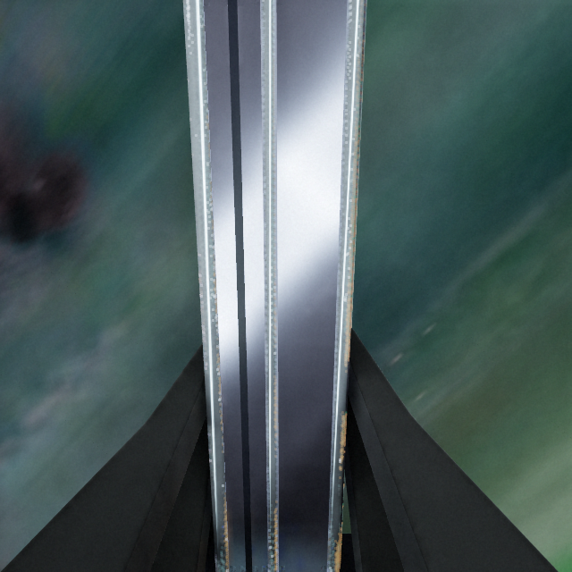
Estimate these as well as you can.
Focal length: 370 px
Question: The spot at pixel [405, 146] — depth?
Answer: ~0.135 metres

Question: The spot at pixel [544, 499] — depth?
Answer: ~0.175 metres

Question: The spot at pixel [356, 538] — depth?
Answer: ~0.082 metres

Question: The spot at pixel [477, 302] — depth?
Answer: ~0.150 metres

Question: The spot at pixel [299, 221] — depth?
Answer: ~0.067 metres

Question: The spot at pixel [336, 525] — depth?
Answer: ~0.083 metres

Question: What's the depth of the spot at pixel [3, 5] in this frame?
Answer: ~0.124 metres

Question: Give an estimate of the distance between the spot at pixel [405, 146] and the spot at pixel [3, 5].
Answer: ~0.147 metres

